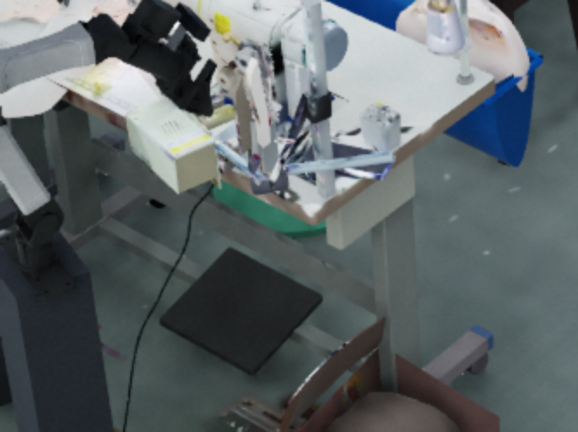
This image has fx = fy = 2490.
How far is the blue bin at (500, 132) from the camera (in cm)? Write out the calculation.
Physical span ≈ 24.0 cm
Opposite edges: (480, 150), (531, 48)
Apparent span = √((531 - 480)² + (150 - 48)²) = 114 px
Depth = focal length × physical span / apparent span = 2490 × 24.0 / 114 = 524.2 cm
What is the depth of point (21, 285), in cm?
436.9
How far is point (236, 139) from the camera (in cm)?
451.6
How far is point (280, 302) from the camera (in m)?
5.347
